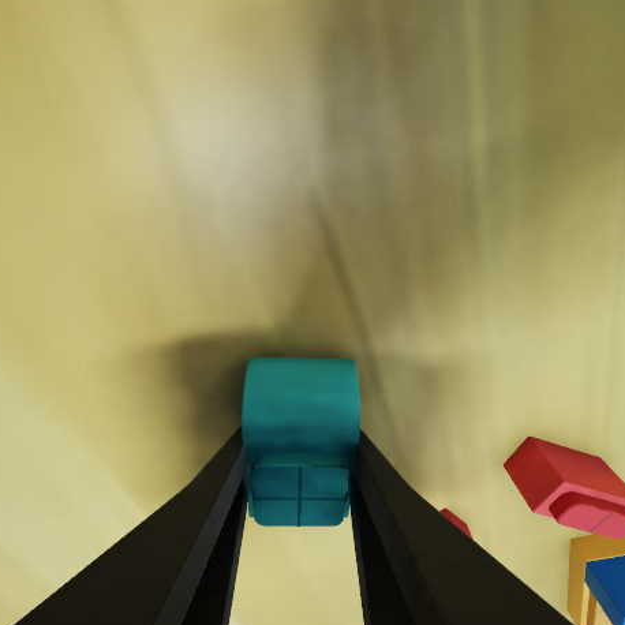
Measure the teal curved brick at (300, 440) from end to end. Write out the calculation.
Real span ≈ 5.0 cm
Edge pixels: (300, 359), (300, 526)
Apparent span = 526 − 359 = 167 px
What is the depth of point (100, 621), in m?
0.04
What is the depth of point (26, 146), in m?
0.08
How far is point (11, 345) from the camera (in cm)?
10.3
